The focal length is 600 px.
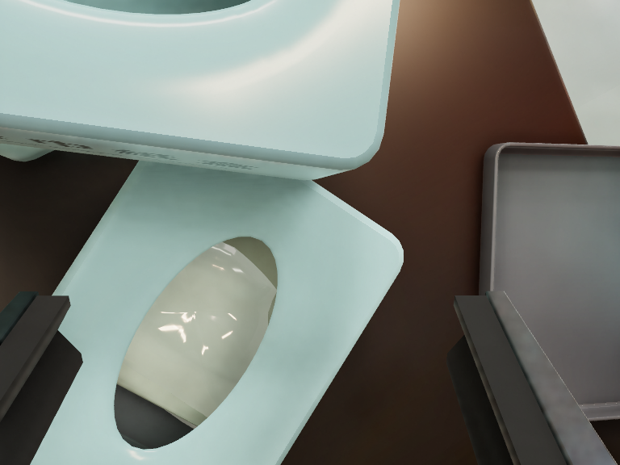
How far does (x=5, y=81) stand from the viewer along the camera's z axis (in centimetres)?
14.2

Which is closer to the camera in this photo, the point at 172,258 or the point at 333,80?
the point at 333,80

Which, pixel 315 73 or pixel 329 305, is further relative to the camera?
pixel 329 305

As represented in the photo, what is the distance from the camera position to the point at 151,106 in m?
0.15

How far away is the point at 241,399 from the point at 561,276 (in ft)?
0.67

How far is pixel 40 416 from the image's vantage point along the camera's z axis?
13.0 centimetres

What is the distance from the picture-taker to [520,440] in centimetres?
10.3

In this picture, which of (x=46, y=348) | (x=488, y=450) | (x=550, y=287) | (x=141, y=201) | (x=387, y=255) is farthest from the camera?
(x=550, y=287)

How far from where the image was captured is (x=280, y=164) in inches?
6.53

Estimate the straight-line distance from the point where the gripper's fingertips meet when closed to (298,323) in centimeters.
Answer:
7.3

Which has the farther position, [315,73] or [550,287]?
[550,287]

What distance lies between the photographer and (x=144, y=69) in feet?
0.49

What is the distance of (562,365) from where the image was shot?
1.136 ft

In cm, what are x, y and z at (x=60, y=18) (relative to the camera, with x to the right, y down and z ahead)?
(-6.0, -5.2, 14.5)

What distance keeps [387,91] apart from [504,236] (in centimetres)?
19.5

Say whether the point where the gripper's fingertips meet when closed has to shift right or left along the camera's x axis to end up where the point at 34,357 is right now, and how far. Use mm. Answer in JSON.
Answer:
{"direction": "left", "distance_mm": 46}

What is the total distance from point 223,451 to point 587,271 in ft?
0.76

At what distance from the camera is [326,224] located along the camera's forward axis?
9.16 inches

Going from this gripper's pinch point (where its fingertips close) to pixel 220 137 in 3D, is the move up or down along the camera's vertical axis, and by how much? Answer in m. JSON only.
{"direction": "up", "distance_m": 0.039}

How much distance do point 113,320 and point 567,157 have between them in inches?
10.10

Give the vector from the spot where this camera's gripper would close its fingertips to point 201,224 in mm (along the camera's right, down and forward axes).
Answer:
(-29, -18, 60)

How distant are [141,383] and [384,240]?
0.444ft

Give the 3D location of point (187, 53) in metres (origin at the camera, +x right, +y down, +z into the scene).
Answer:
(-0.031, -0.045, 0.151)

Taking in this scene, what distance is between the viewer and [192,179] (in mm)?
221

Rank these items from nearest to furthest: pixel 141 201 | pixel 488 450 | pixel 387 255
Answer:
pixel 488 450, pixel 141 201, pixel 387 255

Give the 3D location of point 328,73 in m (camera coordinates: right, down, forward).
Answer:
(0.005, -0.042, 0.158)
